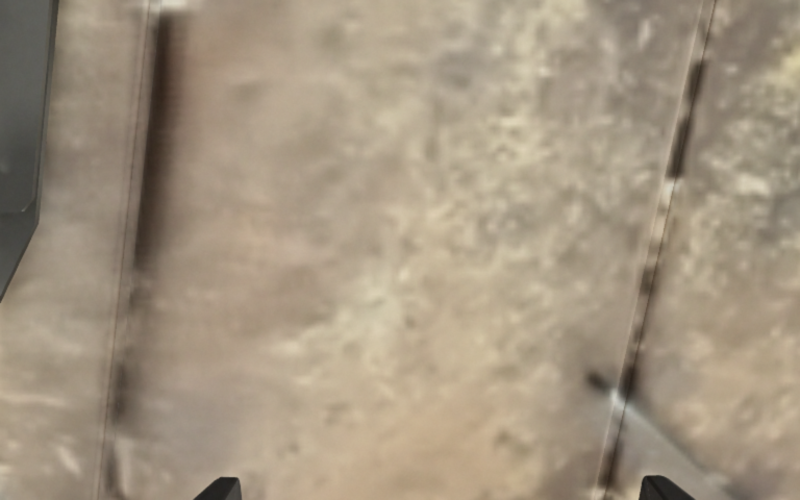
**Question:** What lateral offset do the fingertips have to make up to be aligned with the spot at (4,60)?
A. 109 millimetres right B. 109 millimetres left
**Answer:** B

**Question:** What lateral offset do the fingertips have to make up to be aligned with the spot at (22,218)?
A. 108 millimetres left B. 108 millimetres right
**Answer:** A

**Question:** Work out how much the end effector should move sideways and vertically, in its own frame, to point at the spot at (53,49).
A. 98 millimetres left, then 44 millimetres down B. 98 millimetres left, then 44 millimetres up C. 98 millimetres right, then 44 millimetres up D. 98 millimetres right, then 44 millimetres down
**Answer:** B

